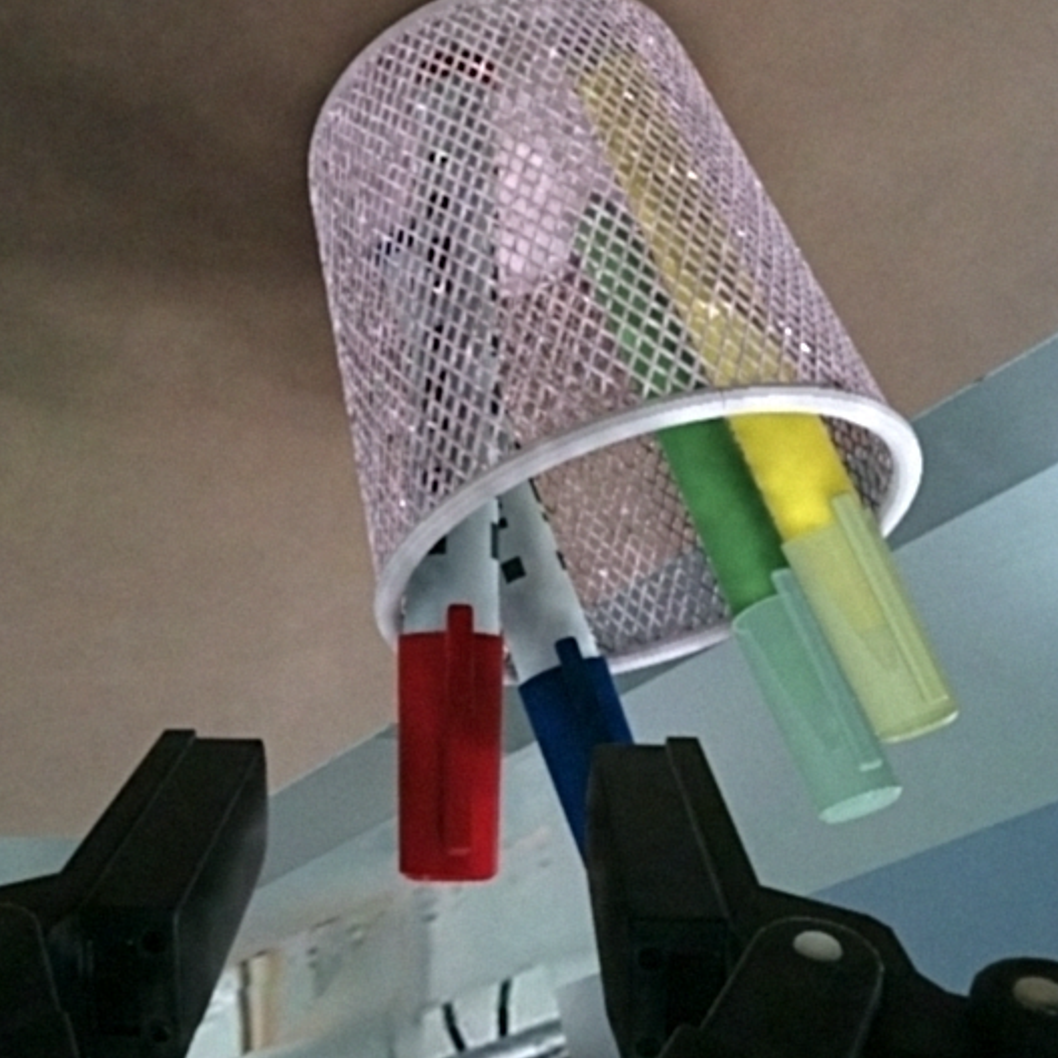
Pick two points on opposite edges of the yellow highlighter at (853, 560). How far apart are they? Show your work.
True span ~ 1.5 cm
Opposite edges: (801, 587), (887, 544)
Span in pixels = sqrt((887 - 801)**2 + (587 - 544)**2) = 96 px
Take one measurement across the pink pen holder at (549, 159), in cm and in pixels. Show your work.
True span ~ 12.5 cm
Opposite edges: (360, 54), (714, 644)
Span in pixels = sqrt((714 - 360)**2 + (644 - 54)**2) = 688 px
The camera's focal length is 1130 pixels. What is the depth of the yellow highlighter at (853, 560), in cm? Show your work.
Distance = focal length * true span / span in pixels = 1130 * 1.5 / 96 = 17.7 cm
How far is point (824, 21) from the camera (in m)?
0.221
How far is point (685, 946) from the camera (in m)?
0.119
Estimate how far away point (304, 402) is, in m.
0.286
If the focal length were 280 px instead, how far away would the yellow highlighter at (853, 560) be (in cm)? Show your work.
Distance = focal length * true span / span in pixels = 280 * 1.5 / 96 = 4.4 cm
